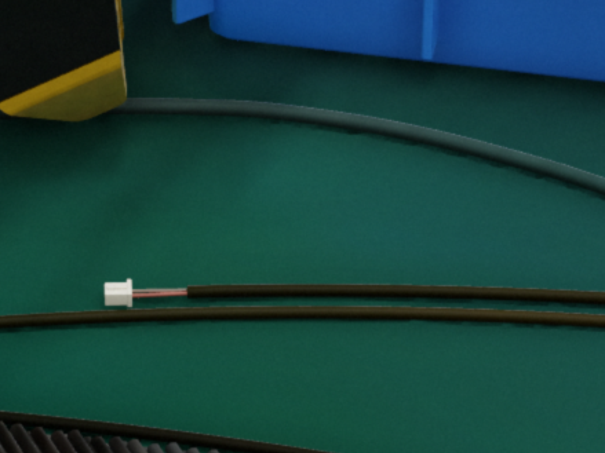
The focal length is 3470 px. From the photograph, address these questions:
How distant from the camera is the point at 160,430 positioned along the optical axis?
0.82 meters

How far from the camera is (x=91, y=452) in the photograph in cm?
79.6

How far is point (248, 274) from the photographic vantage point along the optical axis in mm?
876

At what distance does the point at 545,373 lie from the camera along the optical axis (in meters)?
0.84

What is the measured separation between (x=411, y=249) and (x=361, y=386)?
57 millimetres

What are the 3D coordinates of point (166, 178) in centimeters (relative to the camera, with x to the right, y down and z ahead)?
(-3.6, -1.3, 90.9)

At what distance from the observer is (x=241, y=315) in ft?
2.82

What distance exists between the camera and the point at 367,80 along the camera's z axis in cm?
94.7

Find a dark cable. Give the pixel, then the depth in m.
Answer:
(134, 106), 0.930 m

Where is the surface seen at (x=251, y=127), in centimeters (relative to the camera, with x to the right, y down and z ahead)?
(-1.4, -2.6, 92.9)

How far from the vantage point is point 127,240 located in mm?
887

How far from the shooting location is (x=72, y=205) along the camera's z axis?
899mm
